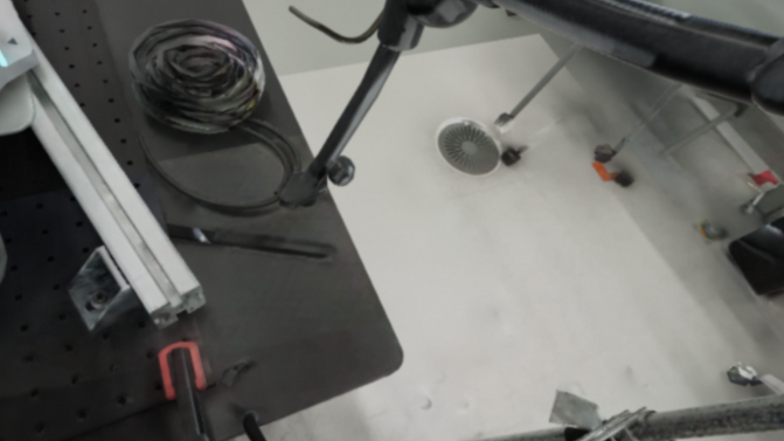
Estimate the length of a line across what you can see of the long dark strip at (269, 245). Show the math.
True size ≈ 14.6 cm
Endpoints: (167, 230), (331, 255)
Size in pixels = √((331 − 167)² + (255 − 230)²) = 166 px
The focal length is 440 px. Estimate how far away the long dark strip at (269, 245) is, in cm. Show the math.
Depth = focal length × true size ÷ size in pixels = 440 × 14.6 ÷ 166 = 38.7 cm
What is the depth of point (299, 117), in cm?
144.5
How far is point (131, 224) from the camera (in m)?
0.339
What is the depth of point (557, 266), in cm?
139.7
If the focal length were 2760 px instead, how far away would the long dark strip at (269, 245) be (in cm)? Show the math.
Depth = focal length × true size ÷ size in pixels = 2760 × 14.6 ÷ 166 = 242.7 cm
